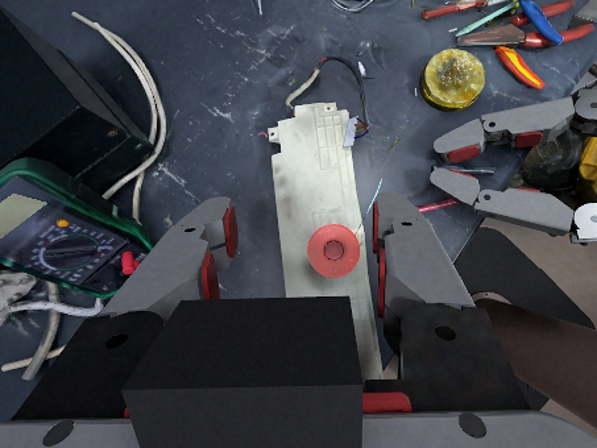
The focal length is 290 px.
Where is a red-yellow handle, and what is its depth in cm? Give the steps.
Pixel: (519, 70)
Edge pixels: (499, 47), (541, 89)
Span in pixels = √((541 - 499)² + (89 - 47)²) = 59 px
Real span ≈ 7.3 cm
Distance from the camera = focal length × real span / span in pixels = 290 × 7.3 / 59 = 35.9 cm
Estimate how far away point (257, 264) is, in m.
0.327
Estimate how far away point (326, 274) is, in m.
0.242
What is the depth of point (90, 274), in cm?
27.5
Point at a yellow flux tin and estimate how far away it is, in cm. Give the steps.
Pixel: (442, 91)
Edge pixels: (435, 107), (469, 52)
Span in pixels = √((469 - 435)² + (107 - 52)²) = 65 px
Real span ≈ 7.7 cm
Distance from the camera = focal length × real span / span in pixels = 290 × 7.7 / 65 = 34.4 cm
